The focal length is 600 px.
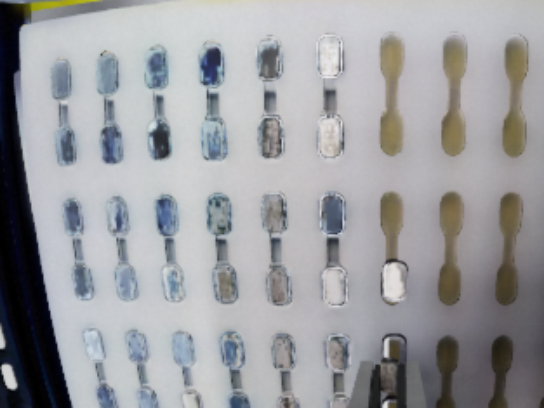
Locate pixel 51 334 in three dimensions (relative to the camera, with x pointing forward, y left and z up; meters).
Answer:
(0.258, 0.103, -0.056)

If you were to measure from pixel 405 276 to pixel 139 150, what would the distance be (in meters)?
0.106

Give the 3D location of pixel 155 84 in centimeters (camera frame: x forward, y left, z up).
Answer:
(20.9, 4.2, 4.3)

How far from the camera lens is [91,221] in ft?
0.746

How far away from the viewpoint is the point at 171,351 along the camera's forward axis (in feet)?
0.758

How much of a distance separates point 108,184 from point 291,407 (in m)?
0.110

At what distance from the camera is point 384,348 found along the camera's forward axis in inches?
8.28

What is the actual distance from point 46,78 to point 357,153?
123 millimetres

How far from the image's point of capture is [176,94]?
20.9 cm

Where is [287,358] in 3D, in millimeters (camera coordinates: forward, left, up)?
(218, -5, -58)

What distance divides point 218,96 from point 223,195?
3.5 centimetres

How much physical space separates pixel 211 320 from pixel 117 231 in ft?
0.162

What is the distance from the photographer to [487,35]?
181 millimetres

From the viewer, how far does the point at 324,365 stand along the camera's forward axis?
0.217 m

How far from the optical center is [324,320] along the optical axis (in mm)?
214

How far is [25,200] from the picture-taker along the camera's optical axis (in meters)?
0.245

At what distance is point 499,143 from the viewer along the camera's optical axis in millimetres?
187
